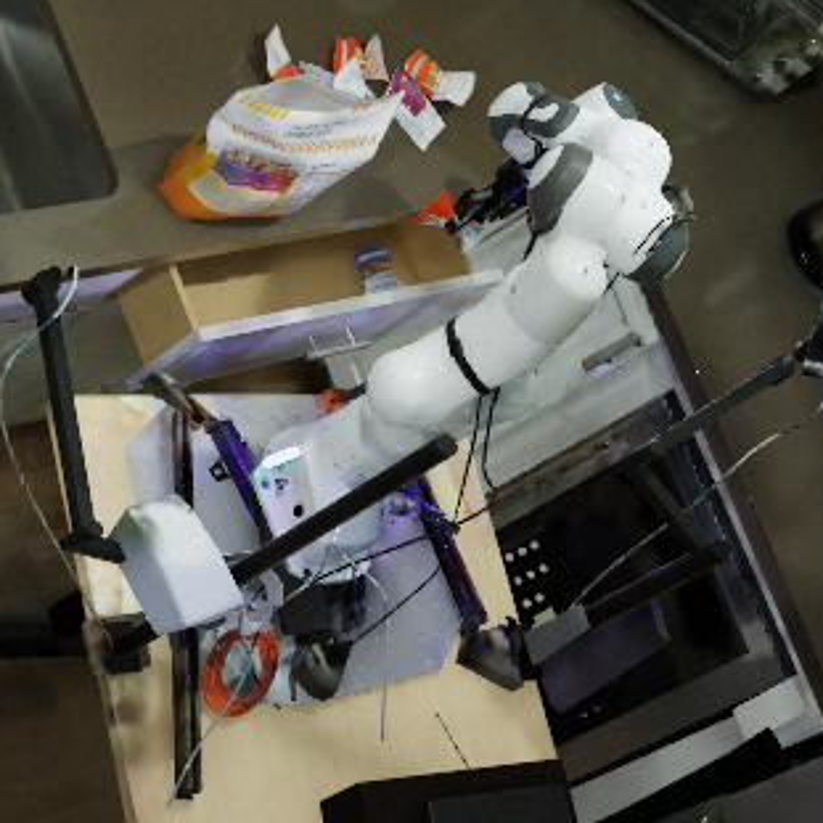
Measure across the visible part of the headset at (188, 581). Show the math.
True span ≈ 12.1 cm
Endpoints: (153, 627), (216, 545)
Span in pixels = sqrt((216 - 153)^2 + (627 - 545)^2) = 103 px
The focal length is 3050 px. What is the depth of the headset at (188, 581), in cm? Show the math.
Distance from the camera = focal length * true span / span in pixels = 3050 * 12.1 / 103 = 358.3 cm
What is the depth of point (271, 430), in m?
4.185
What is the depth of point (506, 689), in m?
4.292
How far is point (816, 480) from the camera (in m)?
4.862
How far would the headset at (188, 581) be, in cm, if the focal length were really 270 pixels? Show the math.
Distance from the camera = focal length * true span / span in pixels = 270 * 12.1 / 103 = 31.7 cm
